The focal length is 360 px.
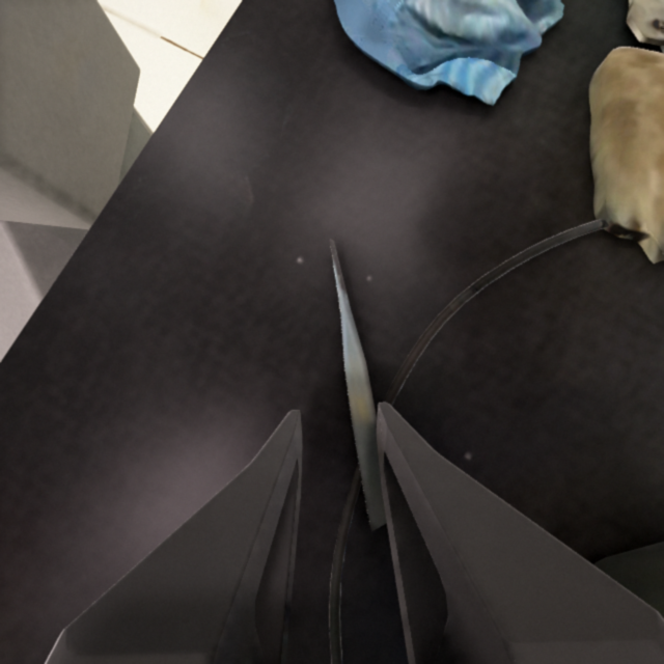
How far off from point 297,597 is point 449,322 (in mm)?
110

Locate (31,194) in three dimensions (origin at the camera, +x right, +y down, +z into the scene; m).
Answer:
(-0.213, -0.097, 0.252)

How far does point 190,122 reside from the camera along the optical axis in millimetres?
143

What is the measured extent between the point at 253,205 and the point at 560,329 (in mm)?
125

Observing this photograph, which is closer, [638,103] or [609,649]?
[609,649]

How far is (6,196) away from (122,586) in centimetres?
32.8

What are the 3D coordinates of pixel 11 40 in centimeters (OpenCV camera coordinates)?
(-18.9, -17.2, 21.0)

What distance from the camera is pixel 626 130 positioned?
126 millimetres

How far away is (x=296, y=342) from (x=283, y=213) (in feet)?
0.17

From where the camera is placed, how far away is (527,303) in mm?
133

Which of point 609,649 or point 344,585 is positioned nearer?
point 609,649

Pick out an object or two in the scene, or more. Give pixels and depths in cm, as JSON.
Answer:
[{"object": "tweezers", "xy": [358, 368], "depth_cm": 12.5}]

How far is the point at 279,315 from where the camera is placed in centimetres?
13.3

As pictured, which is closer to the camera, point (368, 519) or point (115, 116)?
point (368, 519)

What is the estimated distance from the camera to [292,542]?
9.2 centimetres

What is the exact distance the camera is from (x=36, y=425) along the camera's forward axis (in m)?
0.13

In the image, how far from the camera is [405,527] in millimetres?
91

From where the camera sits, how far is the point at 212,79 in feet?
0.48
